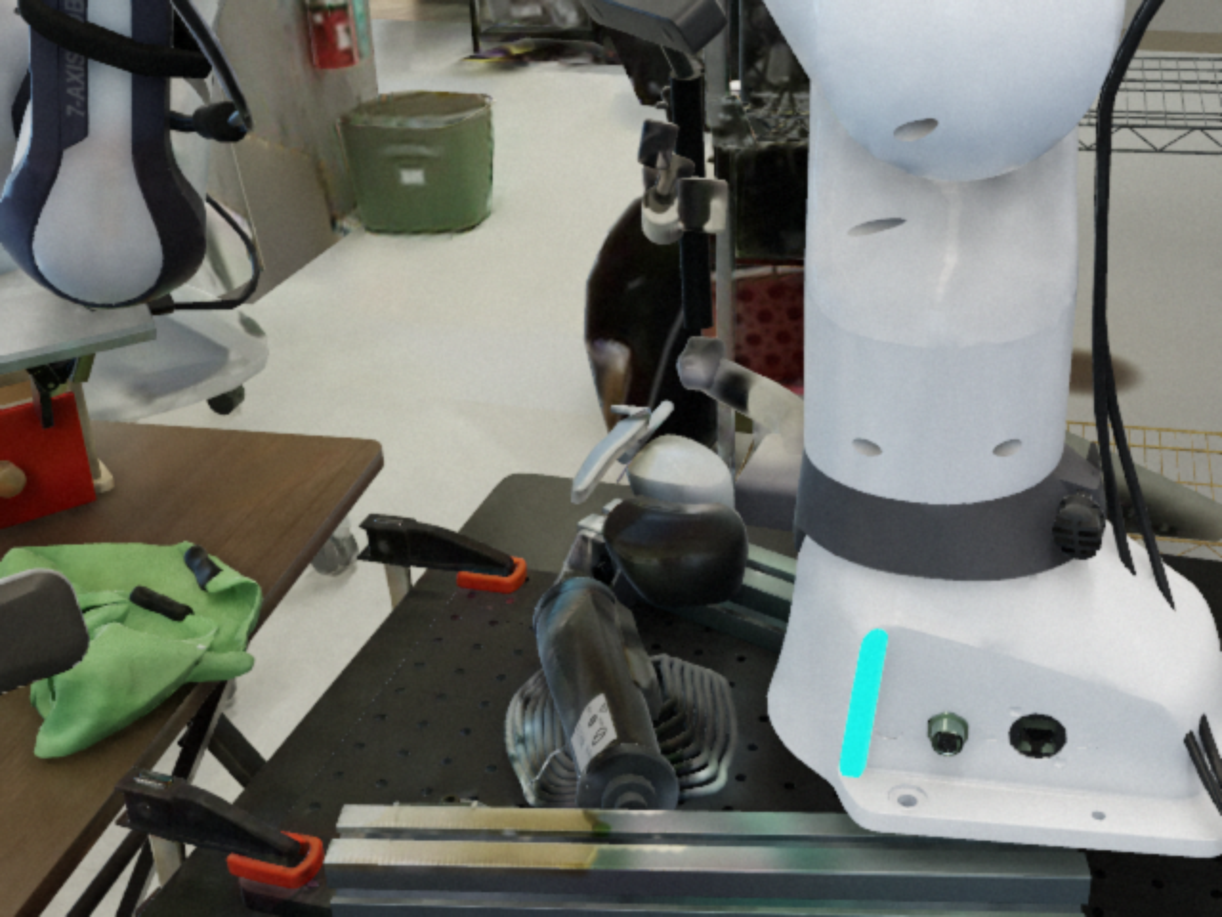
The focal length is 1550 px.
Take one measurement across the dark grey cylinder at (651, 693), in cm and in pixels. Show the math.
True size ≈ 11.7 cm
Edge pixels: (517, 693), (731, 693)
Apparent size = 731 − 517 = 214 px
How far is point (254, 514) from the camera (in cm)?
108.9
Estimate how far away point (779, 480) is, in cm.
102.2
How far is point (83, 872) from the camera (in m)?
1.804
